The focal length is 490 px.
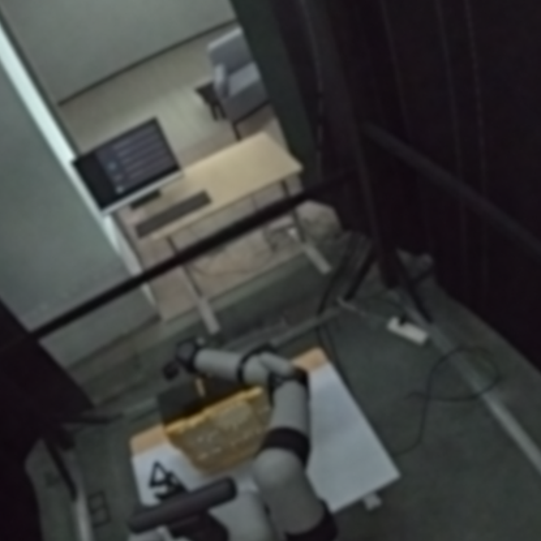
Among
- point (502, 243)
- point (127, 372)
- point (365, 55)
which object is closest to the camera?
point (502, 243)

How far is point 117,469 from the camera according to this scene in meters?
2.358

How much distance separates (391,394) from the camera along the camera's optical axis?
225.9 centimetres

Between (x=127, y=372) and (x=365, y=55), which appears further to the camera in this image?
(x=127, y=372)

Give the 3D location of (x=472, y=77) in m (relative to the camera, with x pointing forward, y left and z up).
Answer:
(1.492, -0.690, 0.651)

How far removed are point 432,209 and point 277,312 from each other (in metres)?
1.092

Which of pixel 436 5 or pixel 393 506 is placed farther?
pixel 393 506

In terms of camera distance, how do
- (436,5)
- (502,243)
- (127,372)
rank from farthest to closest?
(127,372) → (502,243) → (436,5)

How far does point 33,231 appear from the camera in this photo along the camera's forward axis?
2.385 meters

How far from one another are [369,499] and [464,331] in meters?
0.993

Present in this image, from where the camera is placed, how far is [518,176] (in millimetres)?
1553

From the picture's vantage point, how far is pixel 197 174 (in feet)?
9.125

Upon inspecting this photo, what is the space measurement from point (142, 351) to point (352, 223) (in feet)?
5.035

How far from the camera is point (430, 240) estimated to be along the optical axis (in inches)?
96.45

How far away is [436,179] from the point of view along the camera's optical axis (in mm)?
1630

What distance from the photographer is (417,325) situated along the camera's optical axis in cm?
249.9

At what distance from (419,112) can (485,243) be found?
60.1 centimetres

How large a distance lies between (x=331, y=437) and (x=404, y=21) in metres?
1.474

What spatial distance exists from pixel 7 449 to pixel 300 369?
2226mm

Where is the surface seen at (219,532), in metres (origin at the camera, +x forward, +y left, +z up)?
(0.699, 0.075, -0.413)

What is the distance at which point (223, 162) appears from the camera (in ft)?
9.149

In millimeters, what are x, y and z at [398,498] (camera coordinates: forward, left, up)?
(1884, -551, -955)

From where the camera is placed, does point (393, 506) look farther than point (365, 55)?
No
